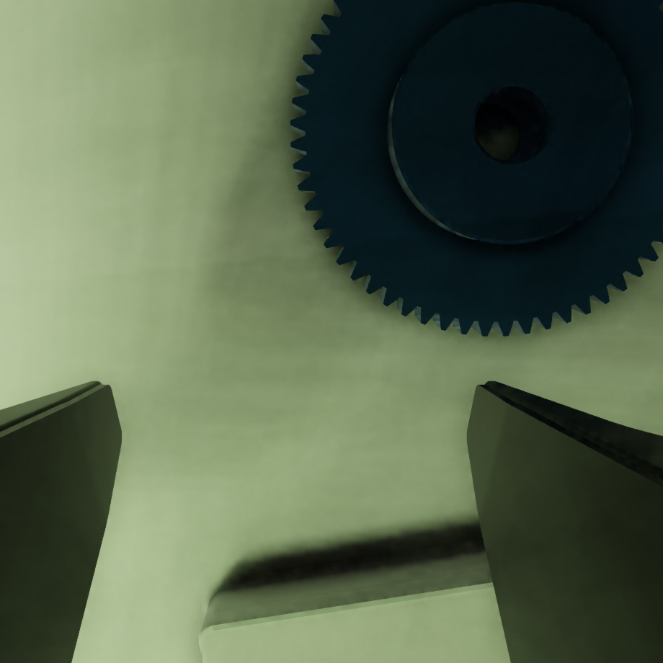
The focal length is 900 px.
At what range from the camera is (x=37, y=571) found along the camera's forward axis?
0.294 feet

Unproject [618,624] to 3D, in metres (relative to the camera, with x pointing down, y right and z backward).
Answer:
(0.023, 0.022, -0.070)

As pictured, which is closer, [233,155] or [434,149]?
[434,149]

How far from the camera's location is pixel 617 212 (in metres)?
0.137

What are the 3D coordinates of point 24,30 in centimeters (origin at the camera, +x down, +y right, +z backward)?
(-4.8, -4.9, -14.2)

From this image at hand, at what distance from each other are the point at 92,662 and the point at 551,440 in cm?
10.7

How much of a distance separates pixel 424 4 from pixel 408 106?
0.063 ft

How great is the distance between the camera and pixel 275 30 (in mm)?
143

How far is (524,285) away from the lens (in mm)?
138

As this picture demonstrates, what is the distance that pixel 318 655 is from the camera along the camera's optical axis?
142mm

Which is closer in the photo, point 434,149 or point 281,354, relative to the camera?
point 434,149

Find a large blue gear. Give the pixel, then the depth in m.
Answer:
(429,68), 0.123 m

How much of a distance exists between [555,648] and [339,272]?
76mm

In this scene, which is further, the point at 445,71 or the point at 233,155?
the point at 233,155

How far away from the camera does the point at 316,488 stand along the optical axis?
0.501ft

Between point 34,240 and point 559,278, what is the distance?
8.5 centimetres

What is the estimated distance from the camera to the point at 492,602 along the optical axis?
0.462ft

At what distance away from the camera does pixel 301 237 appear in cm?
14.7
